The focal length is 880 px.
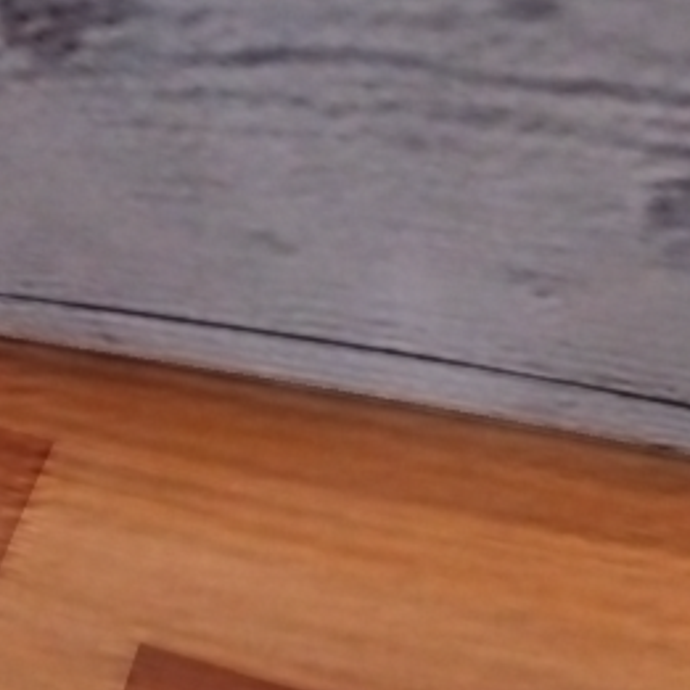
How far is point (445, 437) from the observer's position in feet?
0.463

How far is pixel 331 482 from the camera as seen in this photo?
14.0 cm

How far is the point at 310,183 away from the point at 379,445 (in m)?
0.050

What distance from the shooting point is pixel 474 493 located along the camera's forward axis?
0.134 metres

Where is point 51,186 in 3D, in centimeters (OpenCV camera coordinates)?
(-4.4, -2.4, 12.6)

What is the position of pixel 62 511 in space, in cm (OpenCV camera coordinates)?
(-5.0, 2.8, 14.7)

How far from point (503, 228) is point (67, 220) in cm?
6.9

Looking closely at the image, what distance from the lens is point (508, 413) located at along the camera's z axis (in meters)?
0.139

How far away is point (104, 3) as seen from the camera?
94mm

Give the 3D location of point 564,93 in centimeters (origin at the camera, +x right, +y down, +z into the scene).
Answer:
(2.1, -2.6, 8.5)

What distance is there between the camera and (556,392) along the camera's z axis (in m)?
0.130

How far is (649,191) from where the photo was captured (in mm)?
91

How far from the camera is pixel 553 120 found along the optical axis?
8.8 centimetres

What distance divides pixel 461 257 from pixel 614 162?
0.089 feet

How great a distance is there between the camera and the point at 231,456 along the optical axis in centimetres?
14.7
